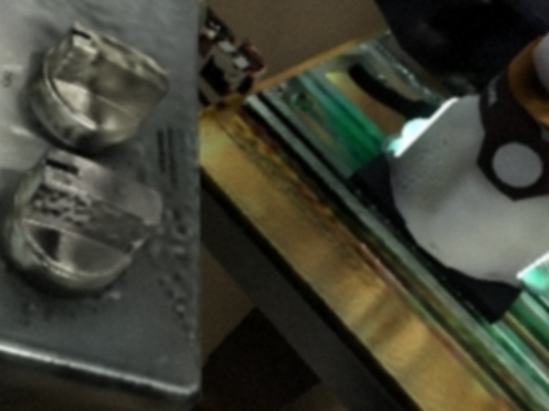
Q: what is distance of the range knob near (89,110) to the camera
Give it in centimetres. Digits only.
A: 25.6
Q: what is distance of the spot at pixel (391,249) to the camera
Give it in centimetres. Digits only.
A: 56.2
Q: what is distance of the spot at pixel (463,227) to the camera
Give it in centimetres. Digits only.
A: 53.5
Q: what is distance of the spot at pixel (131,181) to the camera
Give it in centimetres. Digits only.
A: 22.3
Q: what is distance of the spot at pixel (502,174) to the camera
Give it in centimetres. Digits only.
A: 49.4
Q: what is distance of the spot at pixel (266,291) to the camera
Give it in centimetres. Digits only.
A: 59.5
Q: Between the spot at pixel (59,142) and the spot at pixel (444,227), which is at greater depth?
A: spot at pixel (444,227)
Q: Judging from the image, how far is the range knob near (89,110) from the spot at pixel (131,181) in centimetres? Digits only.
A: 5.2
